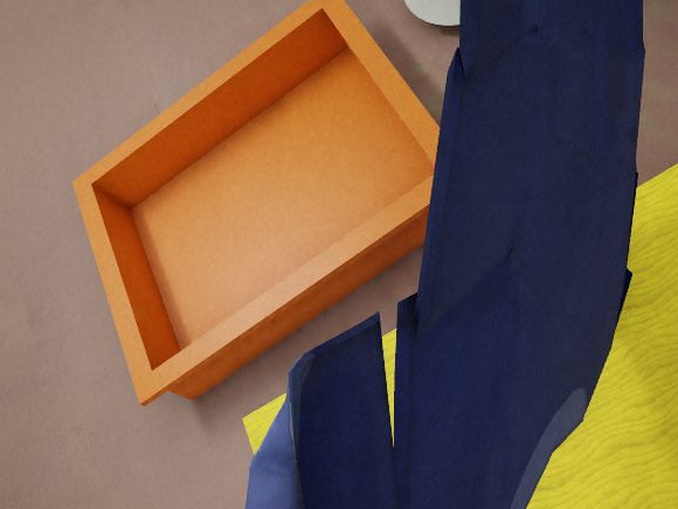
distance from camera to the spot at (82, 167)? (in millimetres)
950 mm
I need the depth offset of the spot at (311, 6) relative to the spot at (625, 96), please. (in millimetres)
394 mm
Which one is closer up, the tub seen at (178, 239) or the spot at (177, 12)?
the tub seen at (178, 239)
